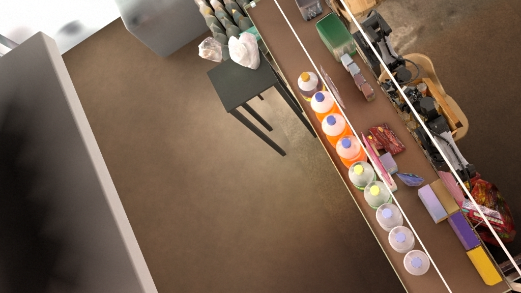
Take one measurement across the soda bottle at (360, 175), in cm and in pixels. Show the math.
Actual span ~ 8.9 cm
Opposite edges: (352, 183), (371, 166)
Apparent span = sqrt((371 - 352)**2 + (183 - 166)**2) = 25 px
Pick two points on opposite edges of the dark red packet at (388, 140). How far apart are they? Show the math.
Actual span ~ 13.4 cm
Opposite edges: (377, 125), (397, 152)
Apparent span = sqrt((397 - 377)**2 + (152 - 125)**2) = 34 px
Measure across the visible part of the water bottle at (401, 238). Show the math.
Actual span ~ 8.0 cm
Opposite edges: (393, 248), (410, 230)
Apparent span = sqrt((410 - 393)**2 + (248 - 230)**2) = 25 px
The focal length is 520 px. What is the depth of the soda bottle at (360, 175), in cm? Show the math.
Depth = focal length * actual span / apparent span = 520 * 8.9 / 25 = 185.1 cm
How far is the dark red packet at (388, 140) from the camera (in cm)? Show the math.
Depth = focal length * actual span / apparent span = 520 * 13.4 / 34 = 204.9 cm
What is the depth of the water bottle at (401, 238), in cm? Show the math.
Depth = focal length * actual span / apparent span = 520 * 8.0 / 25 = 166.4 cm
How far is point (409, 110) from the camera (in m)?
2.370
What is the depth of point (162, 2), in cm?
372.7
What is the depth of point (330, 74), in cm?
219.0
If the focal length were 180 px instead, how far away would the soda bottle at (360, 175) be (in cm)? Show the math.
Depth = focal length * actual span / apparent span = 180 * 8.9 / 25 = 64.1 cm
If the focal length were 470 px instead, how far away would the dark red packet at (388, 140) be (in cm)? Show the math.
Depth = focal length * actual span / apparent span = 470 * 13.4 / 34 = 185.2 cm
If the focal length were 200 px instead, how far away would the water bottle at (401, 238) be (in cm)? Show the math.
Depth = focal length * actual span / apparent span = 200 * 8.0 / 25 = 64.0 cm
